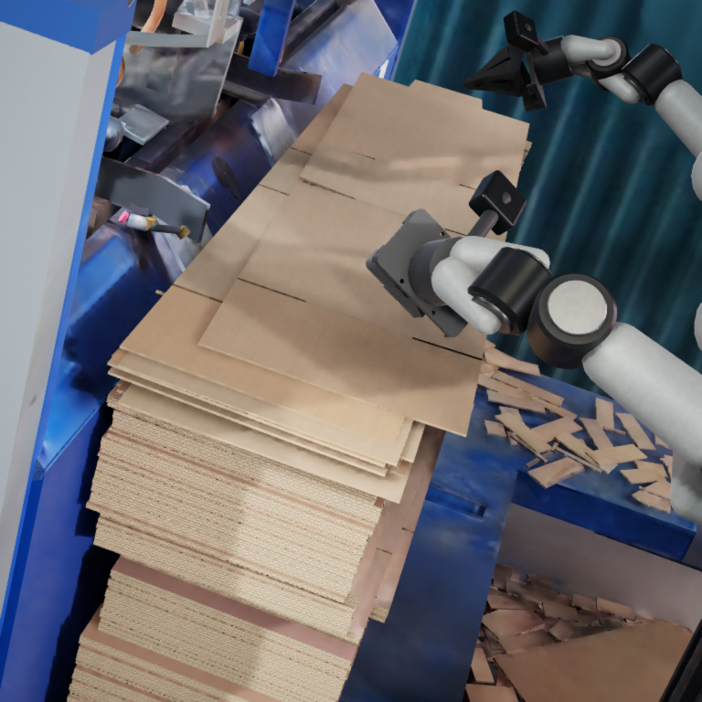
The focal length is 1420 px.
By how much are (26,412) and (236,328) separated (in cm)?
28.9

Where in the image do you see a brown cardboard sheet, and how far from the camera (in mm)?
[195, 294], 1450 mm

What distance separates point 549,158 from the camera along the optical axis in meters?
3.283

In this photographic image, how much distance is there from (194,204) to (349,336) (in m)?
0.238

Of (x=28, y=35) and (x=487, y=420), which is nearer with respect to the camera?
(x=28, y=35)

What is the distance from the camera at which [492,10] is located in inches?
124.53

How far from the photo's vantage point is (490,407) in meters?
2.794

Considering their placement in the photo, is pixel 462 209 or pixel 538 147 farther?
pixel 538 147

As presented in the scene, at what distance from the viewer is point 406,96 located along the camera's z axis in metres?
2.151

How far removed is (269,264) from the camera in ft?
5.076

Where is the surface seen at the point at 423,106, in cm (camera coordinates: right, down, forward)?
(10.9, -36.7, 213.2)

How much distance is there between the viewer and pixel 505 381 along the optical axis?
9.453 feet

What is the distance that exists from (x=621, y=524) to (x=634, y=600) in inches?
17.26

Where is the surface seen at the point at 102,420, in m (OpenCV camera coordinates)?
(-0.245, 0.069, 1.403)

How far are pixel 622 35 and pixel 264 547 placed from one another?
2.088 meters

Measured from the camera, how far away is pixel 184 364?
1325 millimetres

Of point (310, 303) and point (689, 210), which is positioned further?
point (689, 210)

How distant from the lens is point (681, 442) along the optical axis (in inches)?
42.50
